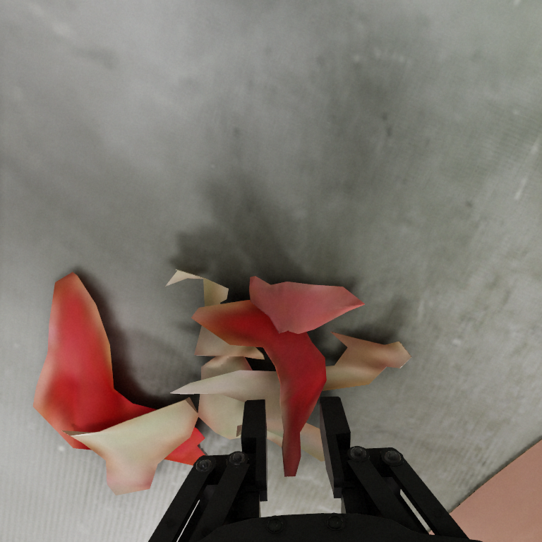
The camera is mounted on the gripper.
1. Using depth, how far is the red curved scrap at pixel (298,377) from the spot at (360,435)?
approximately 55 millimetres
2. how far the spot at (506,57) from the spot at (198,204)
approximately 110 millimetres
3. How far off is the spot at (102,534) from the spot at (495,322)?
approximately 201 millimetres
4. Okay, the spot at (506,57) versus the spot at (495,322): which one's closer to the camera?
the spot at (506,57)
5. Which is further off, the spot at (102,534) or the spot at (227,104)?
the spot at (102,534)
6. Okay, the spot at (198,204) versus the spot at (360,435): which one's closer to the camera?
the spot at (198,204)
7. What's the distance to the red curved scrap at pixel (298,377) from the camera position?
approximately 180 millimetres
